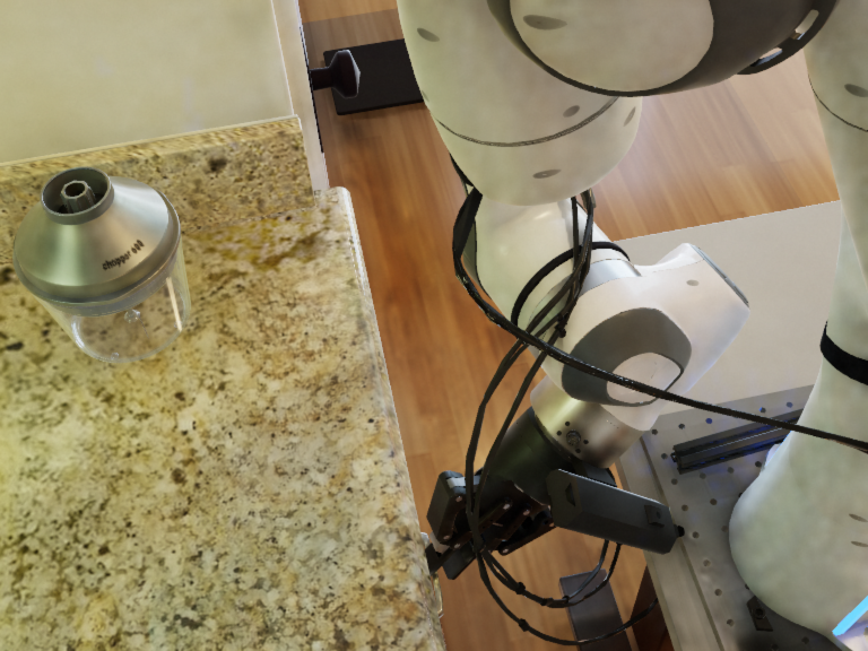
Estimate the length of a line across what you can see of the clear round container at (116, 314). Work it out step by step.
Actual size ≈ 10.8 cm
Edge pixels: (67, 334), (188, 287)
Size in pixels = √((188 - 67)² + (334 - 287)²) = 130 px
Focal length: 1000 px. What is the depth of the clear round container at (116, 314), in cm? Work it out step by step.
Depth = focal length × actual size / size in pixels = 1000 × 10.8 / 130 = 83.1 cm
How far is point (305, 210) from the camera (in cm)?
99.9
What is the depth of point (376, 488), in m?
0.810
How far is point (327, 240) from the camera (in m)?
0.975
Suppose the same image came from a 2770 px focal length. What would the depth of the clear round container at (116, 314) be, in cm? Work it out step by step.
Depth = focal length × actual size / size in pixels = 2770 × 10.8 / 130 = 230.1 cm
